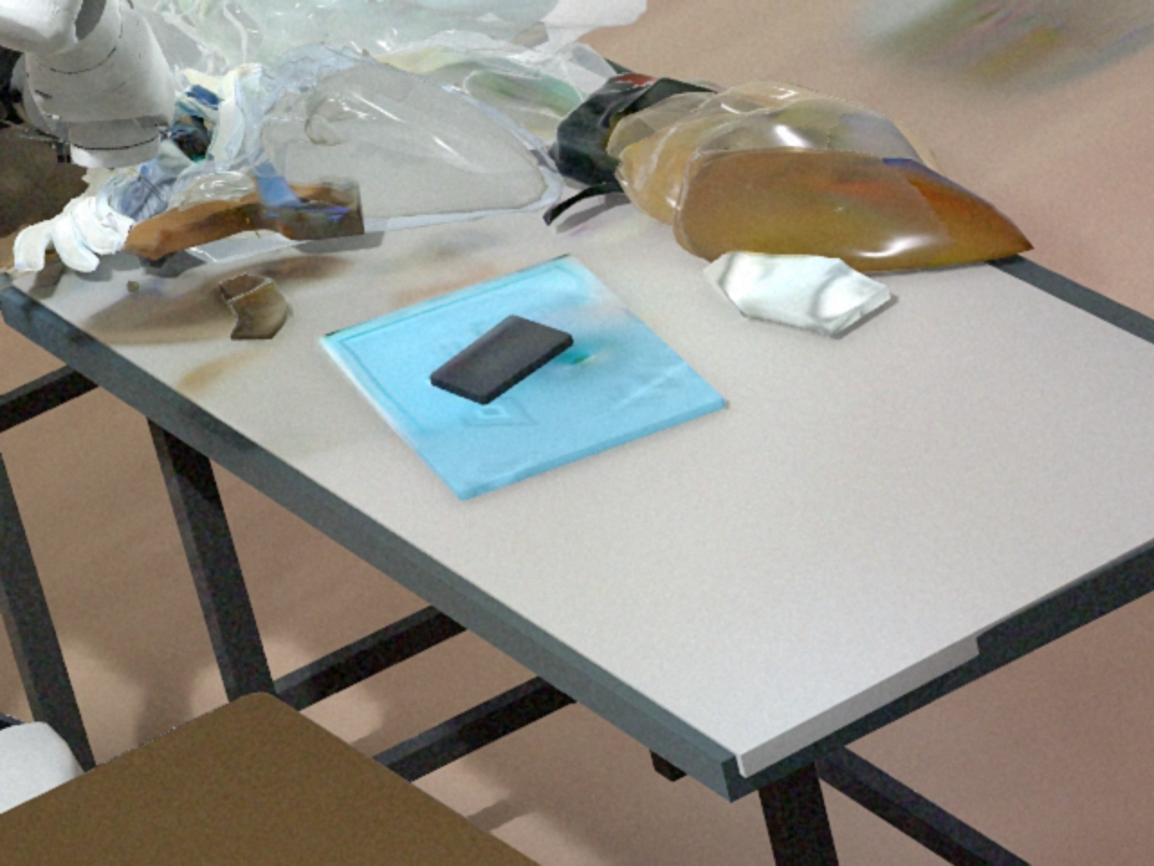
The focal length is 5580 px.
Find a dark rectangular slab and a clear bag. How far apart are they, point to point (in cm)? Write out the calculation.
Dark rectangular slab: pixel (471, 370), depth ≈ 448.3 cm
Clear bag: pixel (428, 136), depth ≈ 473.8 cm
Offset across the image ≈ 20.7 cm
Depth offset = 473.8 − 448.3 = 25.5 cm
Distance = √(offset across the image² + depth offset²) = √(20.7² + 25.5²) = 32.8 cm
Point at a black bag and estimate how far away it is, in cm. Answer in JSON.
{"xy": [574, 148], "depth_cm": 474.2}
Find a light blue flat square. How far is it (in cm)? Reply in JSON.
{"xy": [622, 368], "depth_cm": 444.9}
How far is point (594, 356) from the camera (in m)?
4.480
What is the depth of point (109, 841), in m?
4.486
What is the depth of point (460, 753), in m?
5.166
